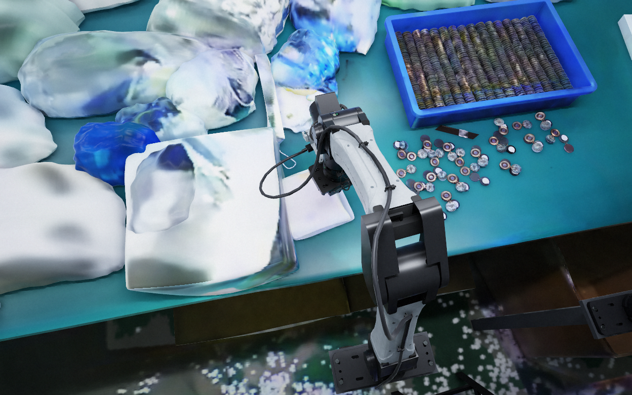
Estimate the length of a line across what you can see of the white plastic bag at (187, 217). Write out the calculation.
Actual span ≈ 32.8 cm
Endpoints: (126, 226), (286, 204)
Span in the image = √((286 − 126)² + (226 − 204)²) = 162 px
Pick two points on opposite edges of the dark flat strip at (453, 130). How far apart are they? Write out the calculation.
Actual span ≈ 9.8 cm
Endpoints: (437, 127), (475, 136)
Span in the image = √((475 − 437)² + (136 − 127)²) = 39 px
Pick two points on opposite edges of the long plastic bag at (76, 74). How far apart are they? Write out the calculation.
Actual span ≈ 38.4 cm
Endpoints: (18, 79), (180, 66)
Span in the image = √((180 − 18)² + (79 − 66)²) = 163 px
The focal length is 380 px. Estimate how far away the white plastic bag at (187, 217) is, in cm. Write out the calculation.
Distance = focal length × actual span / span in the image = 380 × 32.8 / 162 = 76.9 cm
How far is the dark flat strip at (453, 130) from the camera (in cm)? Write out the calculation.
Distance = focal length × actual span / span in the image = 380 × 9.8 / 39 = 95.5 cm
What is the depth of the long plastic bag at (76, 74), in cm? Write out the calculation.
Distance = focal length × actual span / span in the image = 380 × 38.4 / 163 = 89.5 cm
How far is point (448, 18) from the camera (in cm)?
101.9
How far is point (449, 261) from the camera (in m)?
1.306
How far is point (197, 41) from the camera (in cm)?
92.8
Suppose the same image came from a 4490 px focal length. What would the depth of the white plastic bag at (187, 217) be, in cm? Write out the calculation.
Distance = focal length × actual span / span in the image = 4490 × 32.8 / 162 = 909.1 cm
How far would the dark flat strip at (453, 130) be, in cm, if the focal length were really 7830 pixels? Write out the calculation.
Distance = focal length × actual span / span in the image = 7830 × 9.8 / 39 = 1967.5 cm
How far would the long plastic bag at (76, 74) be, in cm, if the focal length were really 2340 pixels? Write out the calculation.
Distance = focal length × actual span / span in the image = 2340 × 38.4 / 163 = 551.3 cm
